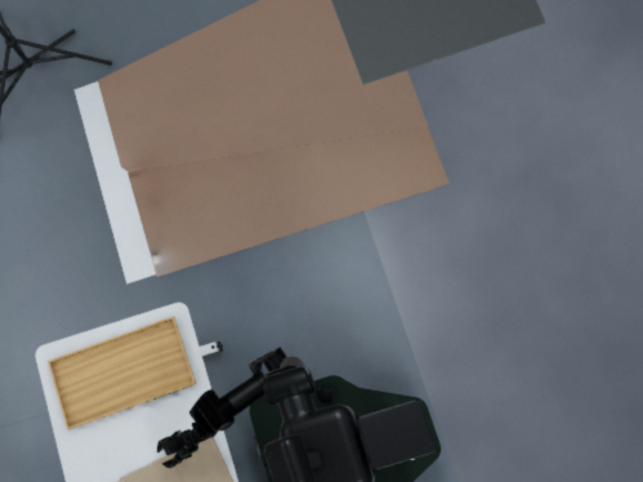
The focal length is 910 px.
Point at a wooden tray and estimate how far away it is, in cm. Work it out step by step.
Position in the image: (86, 380)
Endpoints: (60, 394), (182, 351)
Apparent size = √((182 - 60)² + (394 - 351)²) = 129 px
Actual size ≈ 47.2 cm
Distance = focal length · actual size / apparent size = 910 · 47.2 / 129 = 333.0 cm
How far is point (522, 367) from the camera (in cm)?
389.7
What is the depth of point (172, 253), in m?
4.198
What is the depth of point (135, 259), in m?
4.215
